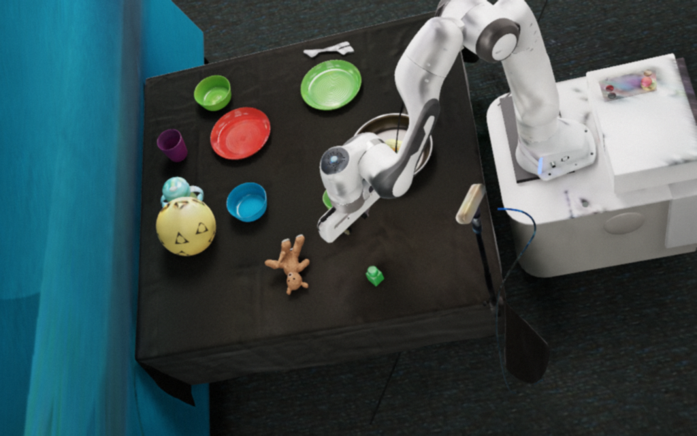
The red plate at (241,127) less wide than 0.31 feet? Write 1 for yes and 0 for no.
0
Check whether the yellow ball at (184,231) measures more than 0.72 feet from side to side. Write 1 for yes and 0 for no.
0
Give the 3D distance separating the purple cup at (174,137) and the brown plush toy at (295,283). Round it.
About 2 feet, straight-line.
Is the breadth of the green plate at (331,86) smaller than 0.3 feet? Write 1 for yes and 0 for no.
0
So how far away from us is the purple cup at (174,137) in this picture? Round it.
9 feet from the camera.
